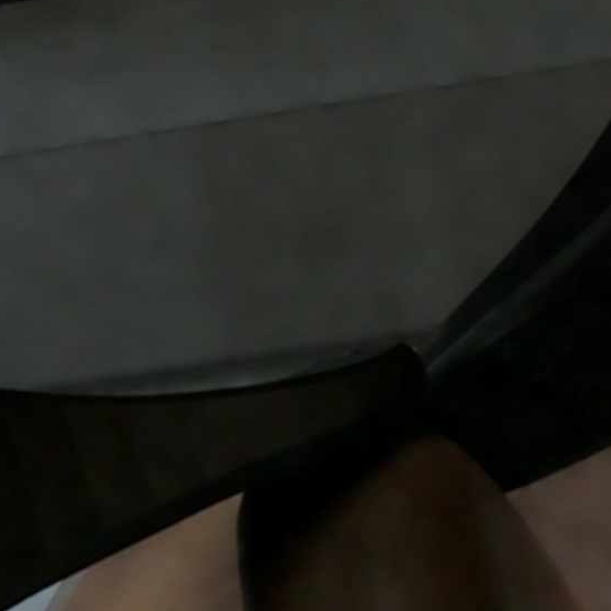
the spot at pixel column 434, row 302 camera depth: 65.6cm.
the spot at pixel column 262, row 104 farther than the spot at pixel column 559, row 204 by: 43.8cm.
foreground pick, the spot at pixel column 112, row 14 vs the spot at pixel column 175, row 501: The spot at pixel column 175, row 501.
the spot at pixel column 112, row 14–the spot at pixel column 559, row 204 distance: 47.3cm.
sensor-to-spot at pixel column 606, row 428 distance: 27.4cm.
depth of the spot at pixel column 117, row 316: 66.3cm.
